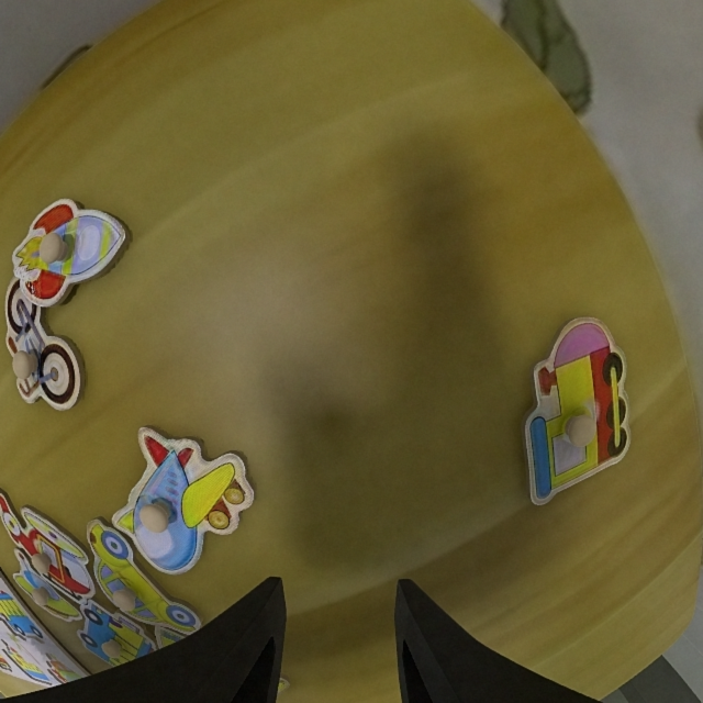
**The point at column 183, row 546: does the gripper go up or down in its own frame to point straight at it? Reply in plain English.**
For pointing at the point at column 183, row 546, the required vertical shift in gripper coordinates is down.

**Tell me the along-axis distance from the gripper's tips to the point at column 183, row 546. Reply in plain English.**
The axial distance from the jaws to the point at column 183, row 546 is 0.044 m.

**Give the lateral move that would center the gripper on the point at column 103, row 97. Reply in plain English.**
To line the gripper up with the point at column 103, row 97, it needs to move 0.108 m to the left.

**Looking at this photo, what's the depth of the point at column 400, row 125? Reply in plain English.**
From where the picture was taken, the point at column 400, row 125 is about 0.106 m away.

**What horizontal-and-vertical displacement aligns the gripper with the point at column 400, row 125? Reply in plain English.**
You point straight at the point at column 400, row 125 after moving 0.020 m to the right and 0.134 m up.

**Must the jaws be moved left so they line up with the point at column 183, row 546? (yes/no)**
yes

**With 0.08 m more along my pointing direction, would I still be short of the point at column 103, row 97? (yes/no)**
no

